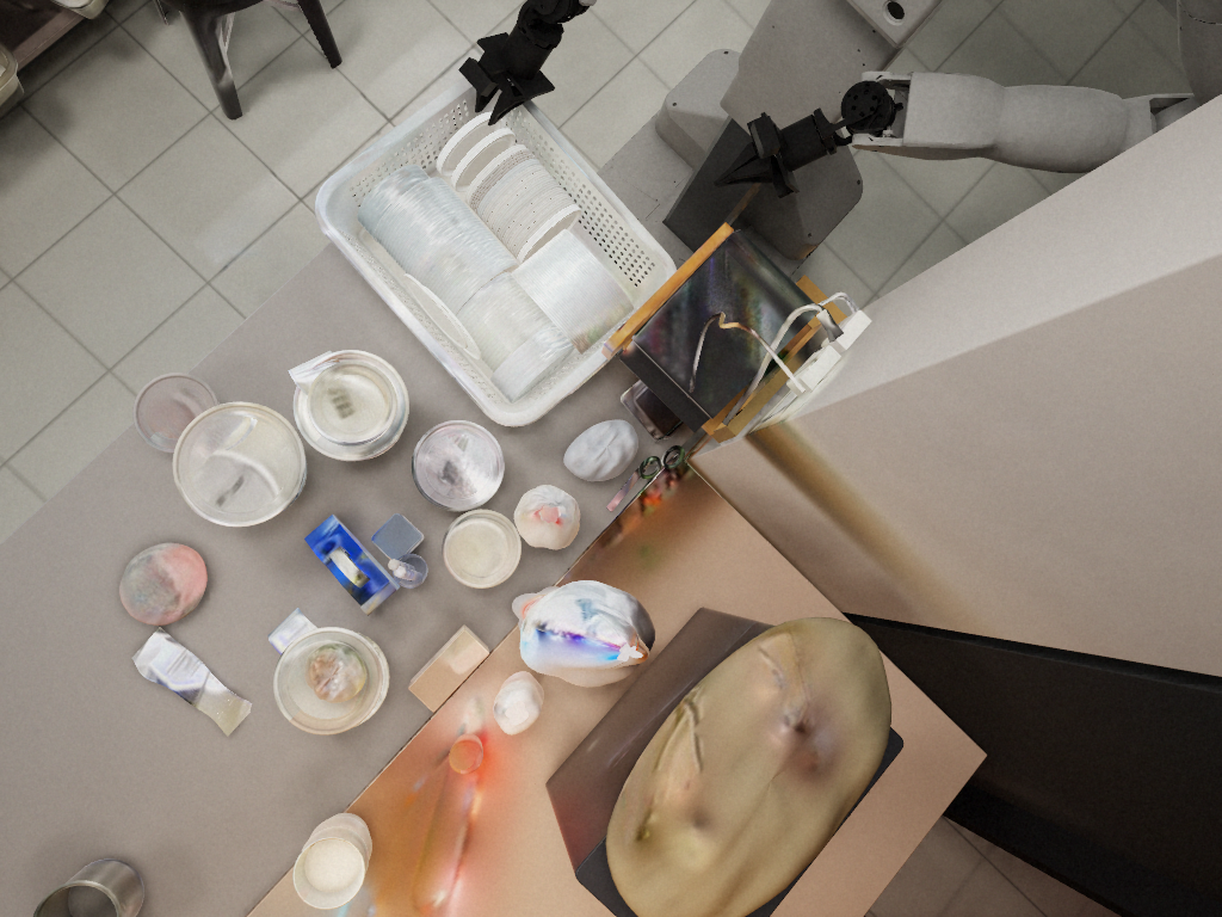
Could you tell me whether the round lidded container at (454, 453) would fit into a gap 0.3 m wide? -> yep
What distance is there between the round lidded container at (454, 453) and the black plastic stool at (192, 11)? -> 1.23 m
